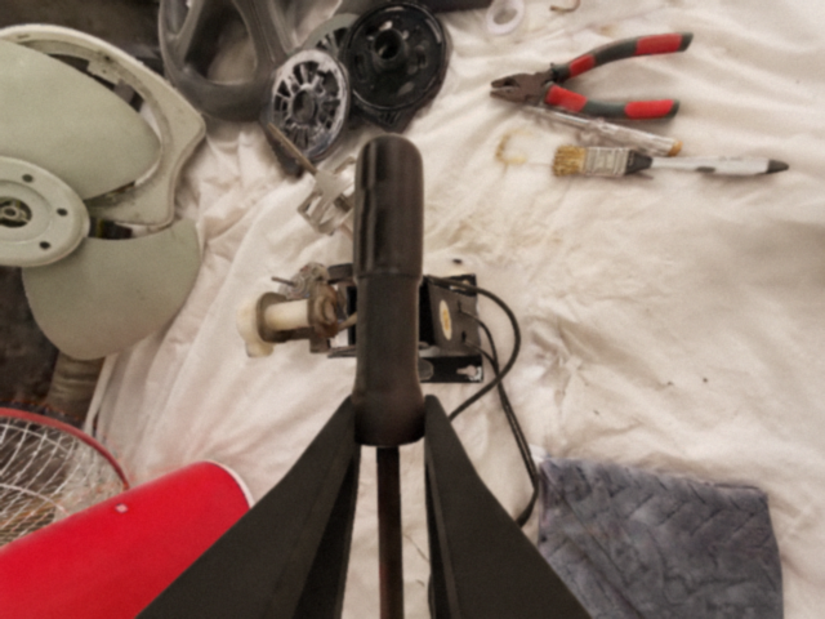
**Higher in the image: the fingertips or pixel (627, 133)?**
pixel (627, 133)

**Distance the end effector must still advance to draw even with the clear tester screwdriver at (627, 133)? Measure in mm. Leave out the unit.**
274

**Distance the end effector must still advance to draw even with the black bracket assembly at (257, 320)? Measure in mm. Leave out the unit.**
98

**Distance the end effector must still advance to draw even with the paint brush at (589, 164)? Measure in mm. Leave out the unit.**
271

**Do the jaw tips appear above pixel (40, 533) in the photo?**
yes

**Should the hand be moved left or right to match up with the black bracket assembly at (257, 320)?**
left

